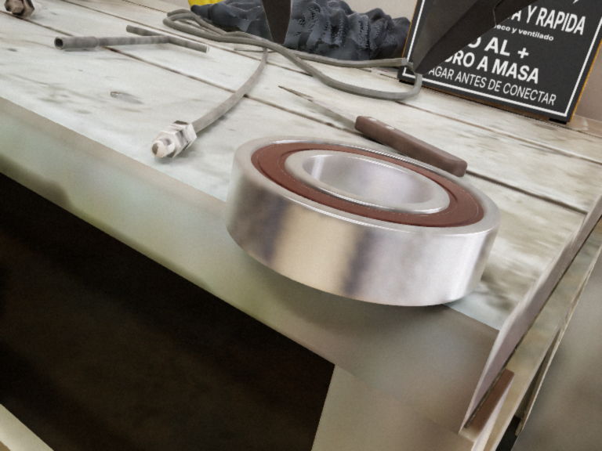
Euclidean distance the grey cable seen at column 201, row 34 to the long thin metal rod seen at column 178, row 131 (meters): 0.528
measured depth of the long thin metal rod seen at column 178, row 131 (meters): 0.275
measured depth of the small knife seen at column 411, row 148 (meters): 0.369
